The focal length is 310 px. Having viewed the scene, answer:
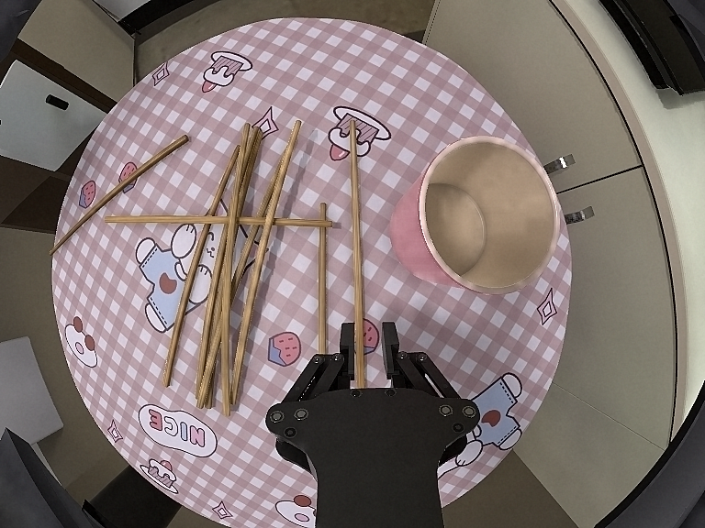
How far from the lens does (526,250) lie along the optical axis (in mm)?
173

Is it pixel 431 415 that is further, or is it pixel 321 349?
pixel 321 349

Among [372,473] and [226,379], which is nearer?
[372,473]

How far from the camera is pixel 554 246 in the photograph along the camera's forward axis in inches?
5.65

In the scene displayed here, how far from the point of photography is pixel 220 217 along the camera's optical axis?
9.45 inches

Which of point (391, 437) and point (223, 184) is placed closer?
point (391, 437)

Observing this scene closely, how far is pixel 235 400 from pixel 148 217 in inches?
7.35

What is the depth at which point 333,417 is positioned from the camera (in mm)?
115

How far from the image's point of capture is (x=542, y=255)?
5.97 inches

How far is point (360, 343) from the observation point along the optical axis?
0.248m

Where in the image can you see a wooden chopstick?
(361, 355)

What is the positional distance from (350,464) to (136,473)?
0.550 m

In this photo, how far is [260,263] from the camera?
0.772 feet

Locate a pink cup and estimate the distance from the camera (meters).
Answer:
(497,245), 0.221 meters

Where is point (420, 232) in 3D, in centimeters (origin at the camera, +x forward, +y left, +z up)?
(14.5, -3.3, 1.5)

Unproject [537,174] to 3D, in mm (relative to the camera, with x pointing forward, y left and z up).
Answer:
(148, -104, 51)

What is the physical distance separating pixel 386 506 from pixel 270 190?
231mm

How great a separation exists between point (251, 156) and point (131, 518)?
0.545 metres

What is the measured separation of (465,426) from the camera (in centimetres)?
10.8
